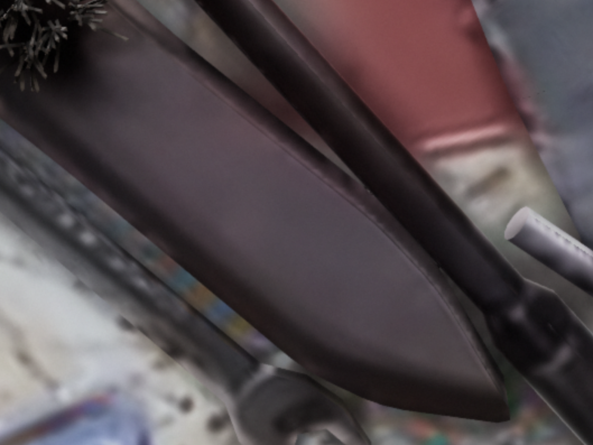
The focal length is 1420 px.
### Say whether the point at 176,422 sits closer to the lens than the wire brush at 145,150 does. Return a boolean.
False

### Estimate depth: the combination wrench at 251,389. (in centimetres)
27.6 cm

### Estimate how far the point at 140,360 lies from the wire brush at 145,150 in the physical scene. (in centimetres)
5.1 cm

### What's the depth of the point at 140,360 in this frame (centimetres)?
28.0 cm

